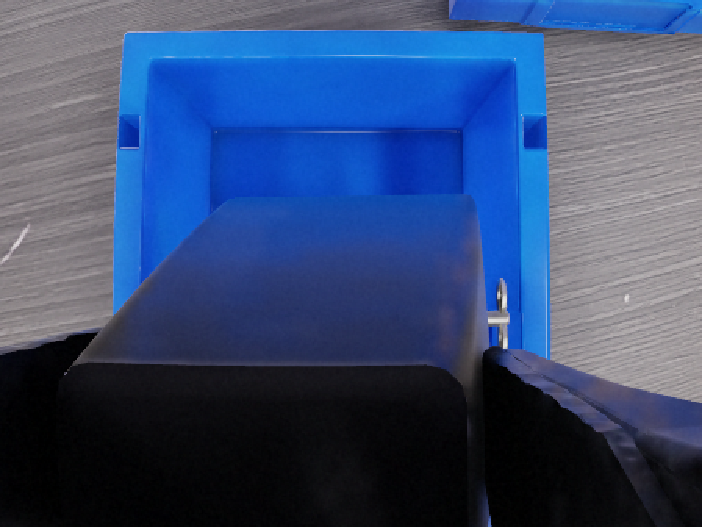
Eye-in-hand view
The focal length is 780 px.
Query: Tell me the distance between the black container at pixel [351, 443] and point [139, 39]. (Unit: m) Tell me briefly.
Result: roughly 0.232 m
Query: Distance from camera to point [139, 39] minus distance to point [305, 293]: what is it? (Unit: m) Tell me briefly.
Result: 0.164 m farther.
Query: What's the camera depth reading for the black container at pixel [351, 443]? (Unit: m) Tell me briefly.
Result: Approximately 0.064 m.
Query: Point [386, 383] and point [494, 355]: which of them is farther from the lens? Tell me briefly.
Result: Looks like point [494, 355].
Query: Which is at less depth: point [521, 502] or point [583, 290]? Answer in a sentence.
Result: Point [521, 502] is the nearer one.
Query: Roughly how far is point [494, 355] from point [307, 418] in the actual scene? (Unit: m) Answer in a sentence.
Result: That's roughly 0.046 m.
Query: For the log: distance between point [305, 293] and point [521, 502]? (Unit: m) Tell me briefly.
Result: ~0.037 m
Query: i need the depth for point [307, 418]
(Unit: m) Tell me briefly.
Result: About 0.064 m.
